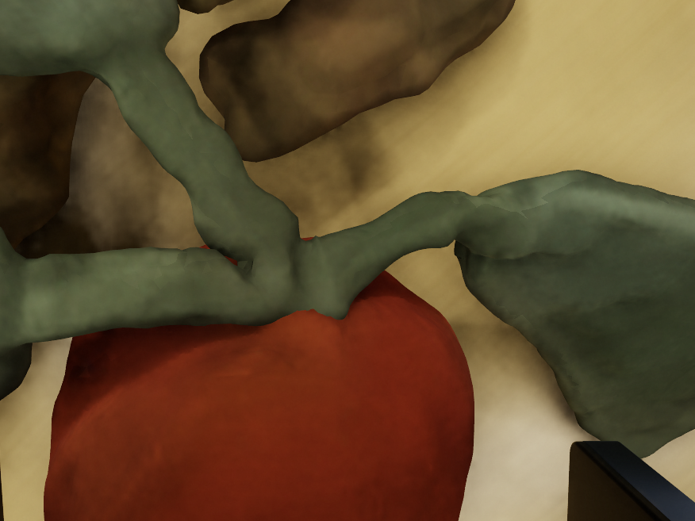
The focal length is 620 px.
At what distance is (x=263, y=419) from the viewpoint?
77mm

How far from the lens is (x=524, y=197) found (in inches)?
3.88

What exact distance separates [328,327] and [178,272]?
2.2 cm

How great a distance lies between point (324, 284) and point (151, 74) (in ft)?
0.12

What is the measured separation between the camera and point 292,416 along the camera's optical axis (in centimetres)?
7.8

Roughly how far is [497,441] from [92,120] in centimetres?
11.8

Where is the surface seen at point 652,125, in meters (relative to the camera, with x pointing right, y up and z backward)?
(0.068, 0.030, -0.141)

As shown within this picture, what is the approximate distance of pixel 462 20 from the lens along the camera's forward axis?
11.4cm

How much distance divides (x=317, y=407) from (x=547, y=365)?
8.4 centimetres

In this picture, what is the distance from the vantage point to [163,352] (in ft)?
0.27

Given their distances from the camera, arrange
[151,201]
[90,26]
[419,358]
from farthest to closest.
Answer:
[151,201]
[419,358]
[90,26]

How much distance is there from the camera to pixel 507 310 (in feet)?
0.37

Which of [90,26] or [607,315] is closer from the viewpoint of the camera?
[90,26]

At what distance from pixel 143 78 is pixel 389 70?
51 mm

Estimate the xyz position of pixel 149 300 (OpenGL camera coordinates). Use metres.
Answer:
(-0.023, -0.005, -0.073)

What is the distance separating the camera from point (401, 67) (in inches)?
4.45

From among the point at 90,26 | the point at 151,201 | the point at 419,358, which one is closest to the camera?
the point at 90,26

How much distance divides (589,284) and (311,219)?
60 mm

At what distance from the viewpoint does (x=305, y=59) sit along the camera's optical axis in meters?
0.11

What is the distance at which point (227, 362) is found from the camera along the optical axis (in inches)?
3.13

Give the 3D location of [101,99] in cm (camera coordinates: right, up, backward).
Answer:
(-5.3, 3.5, -13.5)

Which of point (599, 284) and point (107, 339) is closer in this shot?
point (107, 339)
